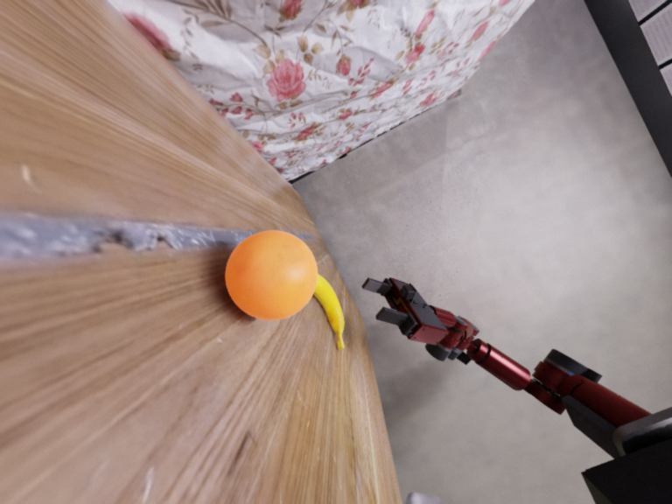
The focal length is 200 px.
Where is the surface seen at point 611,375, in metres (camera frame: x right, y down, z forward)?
(1.321, 0.594, 0.957)

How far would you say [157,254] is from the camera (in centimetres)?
12.2

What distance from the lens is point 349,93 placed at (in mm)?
507

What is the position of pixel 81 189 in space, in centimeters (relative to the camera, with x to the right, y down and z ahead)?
(-12.7, -3.1, 10.0)

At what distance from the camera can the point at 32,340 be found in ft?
0.21

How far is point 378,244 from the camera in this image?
100.2 centimetres

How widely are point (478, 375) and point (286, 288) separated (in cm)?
127.9

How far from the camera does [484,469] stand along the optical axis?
1.01 meters

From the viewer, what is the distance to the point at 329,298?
39.1 centimetres

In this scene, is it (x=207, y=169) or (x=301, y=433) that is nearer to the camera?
(x=301, y=433)

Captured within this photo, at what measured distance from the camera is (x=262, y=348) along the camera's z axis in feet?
0.57

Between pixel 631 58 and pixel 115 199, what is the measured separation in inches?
69.76

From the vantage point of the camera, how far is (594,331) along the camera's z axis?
95.4 centimetres

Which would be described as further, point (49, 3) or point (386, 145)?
point (386, 145)

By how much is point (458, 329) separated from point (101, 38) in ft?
2.37

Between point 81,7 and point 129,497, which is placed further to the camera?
point 81,7

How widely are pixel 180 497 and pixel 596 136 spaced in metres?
1.64
